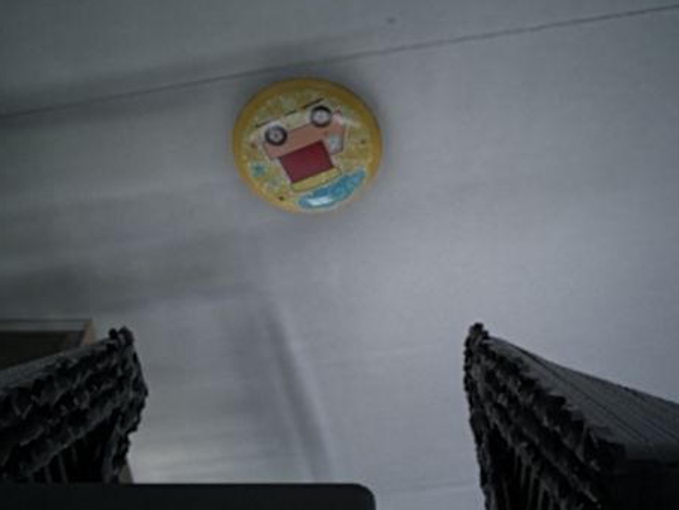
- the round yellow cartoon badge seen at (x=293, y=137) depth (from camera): 20.6 cm
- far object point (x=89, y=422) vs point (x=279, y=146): point (x=279, y=146)
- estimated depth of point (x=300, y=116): 20.2 cm
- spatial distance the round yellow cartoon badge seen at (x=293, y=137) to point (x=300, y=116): 0.7 cm
